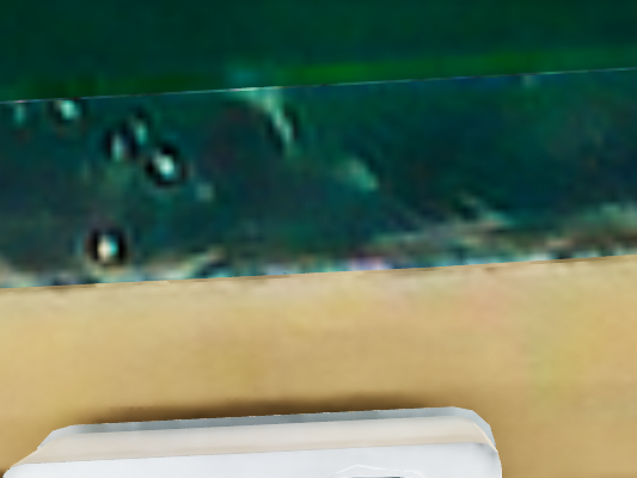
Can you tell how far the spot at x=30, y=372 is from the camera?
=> 8.5 inches
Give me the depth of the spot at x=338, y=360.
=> 8.4 inches
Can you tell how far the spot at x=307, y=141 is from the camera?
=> 8.8 inches
